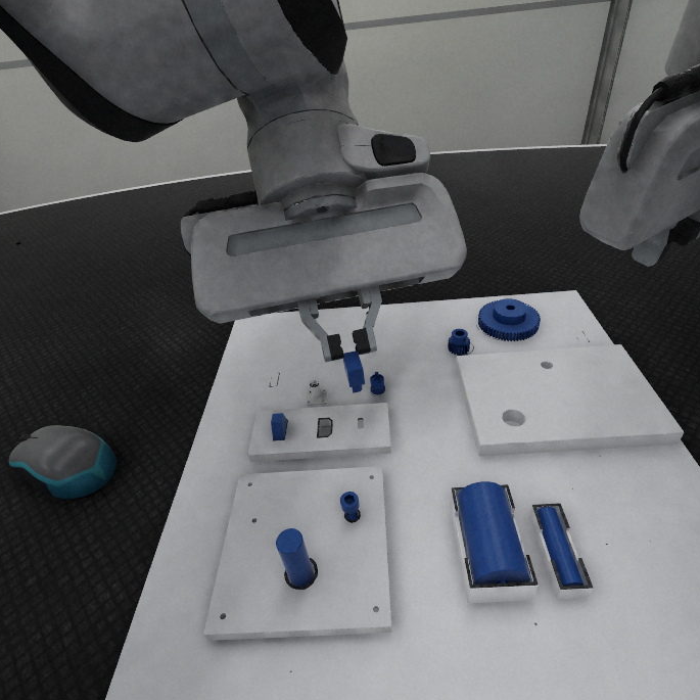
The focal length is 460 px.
**Question:** Now determine: the spot at (x=617, y=162) or the computer mouse at (x=54, y=460), which is farther from the camera?
**Answer:** The computer mouse at (x=54, y=460), I'd say.

**Question:** Now determine: the thin blue rod at (x=554, y=539) or the blue block at (x=354, y=366), which is farther from the camera?
**Answer:** The blue block, I'd say.

**Question:** Now determine: the large blue gear at (x=508, y=324) or the spot at (x=695, y=635), which is farther from the camera?
**Answer:** The large blue gear at (x=508, y=324), I'd say.

**Question:** Now determine: the spot at (x=100, y=606) or the large blue cylinder at (x=507, y=555), which is farther from the camera?
**Answer:** The spot at (x=100, y=606), I'd say.

**Question:** Now determine: the spot at (x=558, y=70) or the spot at (x=380, y=680), which is farther from the camera?
**Answer:** The spot at (x=558, y=70), I'd say.

**Question:** Now determine: the spot at (x=356, y=383) or the spot at (x=484, y=664), which is farther from the camera?
**Answer:** The spot at (x=356, y=383), I'd say.

**Question:** What's the 3D distance the blue block at (x=354, y=366) to the thin blue rod at (x=554, y=539)?
**Answer:** It comes to 170mm.

